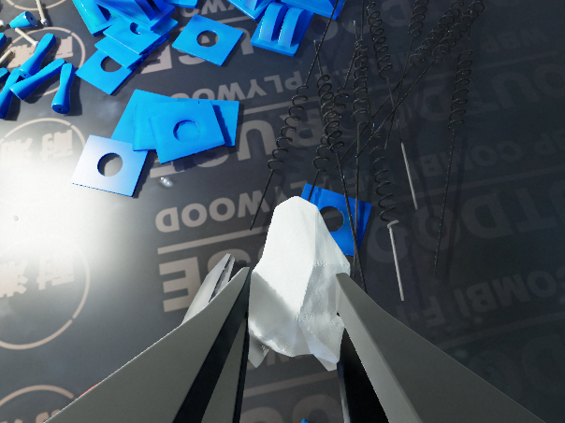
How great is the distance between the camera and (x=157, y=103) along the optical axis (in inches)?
8.34

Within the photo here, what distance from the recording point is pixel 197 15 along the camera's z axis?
241 mm

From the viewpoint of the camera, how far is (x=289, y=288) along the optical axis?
0.10 metres

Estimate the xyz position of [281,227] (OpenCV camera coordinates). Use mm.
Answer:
(0, 5, 113)

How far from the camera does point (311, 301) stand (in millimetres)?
100

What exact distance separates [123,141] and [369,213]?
16.0 cm

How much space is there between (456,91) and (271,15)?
13.4 centimetres

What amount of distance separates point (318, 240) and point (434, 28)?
206 mm

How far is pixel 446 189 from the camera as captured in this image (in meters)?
0.19

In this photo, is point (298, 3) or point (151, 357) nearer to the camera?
point (151, 357)

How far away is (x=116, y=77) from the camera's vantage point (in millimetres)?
224

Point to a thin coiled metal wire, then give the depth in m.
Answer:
(360, 110), 0.201 m

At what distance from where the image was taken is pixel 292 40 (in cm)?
22.8

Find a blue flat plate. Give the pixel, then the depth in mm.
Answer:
(105, 84), 223 mm

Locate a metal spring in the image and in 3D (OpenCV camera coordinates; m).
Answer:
[469,51], at (0.125, -0.107, 0.218)

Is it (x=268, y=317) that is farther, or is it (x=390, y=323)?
(x=268, y=317)

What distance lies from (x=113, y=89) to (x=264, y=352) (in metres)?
0.20

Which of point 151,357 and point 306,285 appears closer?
point 151,357

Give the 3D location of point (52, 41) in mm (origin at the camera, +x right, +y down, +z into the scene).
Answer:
(-166, -123, 234)

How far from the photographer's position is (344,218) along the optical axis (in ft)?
0.62
